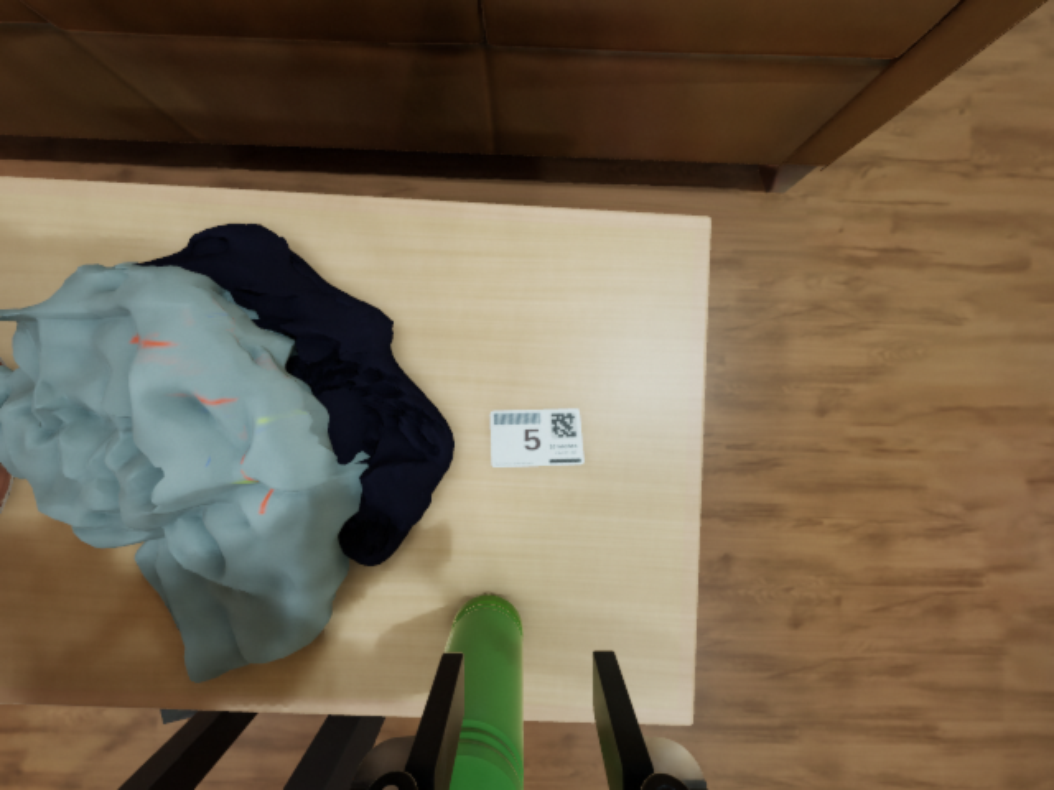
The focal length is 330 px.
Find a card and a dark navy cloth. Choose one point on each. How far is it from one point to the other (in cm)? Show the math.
Card: at (542, 448), depth ≈ 31.8 cm
Dark navy cloth: at (364, 336), depth ≈ 29.3 cm
Gap across the image ≈ 18.7 cm
Depth gap = 31.8 − 29.3 = 2.5 cm
Total distance = √(gap across the image² + depth gap²) = √(18.7² + 2.5²) = 18.9 cm
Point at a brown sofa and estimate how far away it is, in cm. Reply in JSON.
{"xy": [792, 111], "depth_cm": 56.0}
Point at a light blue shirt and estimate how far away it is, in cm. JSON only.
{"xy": [114, 453], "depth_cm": 21.5}
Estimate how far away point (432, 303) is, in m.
0.321
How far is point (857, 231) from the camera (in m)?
0.787
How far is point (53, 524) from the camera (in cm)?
31.2
